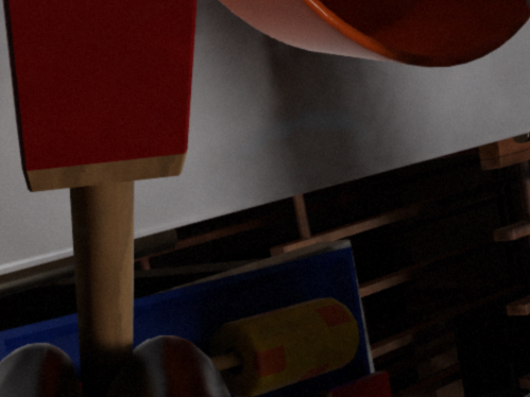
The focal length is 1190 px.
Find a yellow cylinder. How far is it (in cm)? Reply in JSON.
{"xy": [320, 324], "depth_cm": 42.7}
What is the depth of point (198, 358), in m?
0.109
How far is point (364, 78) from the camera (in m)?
0.361
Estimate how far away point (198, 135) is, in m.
0.316
